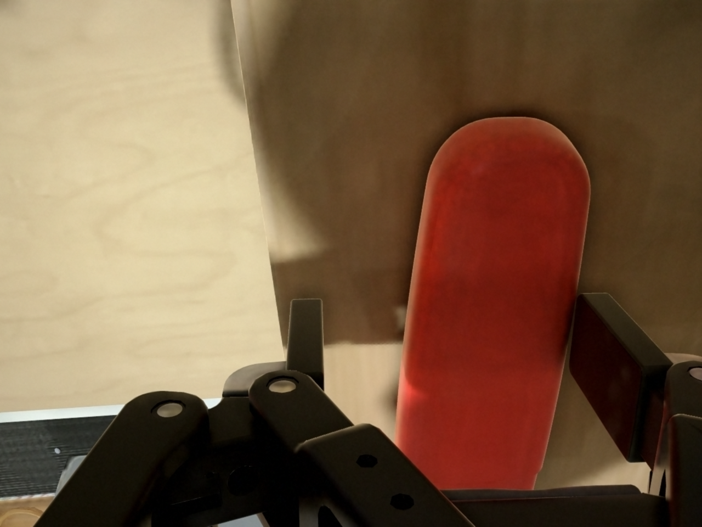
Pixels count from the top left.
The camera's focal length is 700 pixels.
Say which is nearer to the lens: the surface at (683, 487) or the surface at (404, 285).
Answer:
the surface at (683, 487)
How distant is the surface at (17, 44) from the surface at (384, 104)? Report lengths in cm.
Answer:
12.7 centimeters
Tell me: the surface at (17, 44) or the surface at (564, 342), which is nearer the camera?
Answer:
the surface at (564, 342)
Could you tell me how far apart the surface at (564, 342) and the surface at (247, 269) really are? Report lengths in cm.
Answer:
13.2 centimeters
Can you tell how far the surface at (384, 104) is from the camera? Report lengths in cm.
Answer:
14.8 centimeters
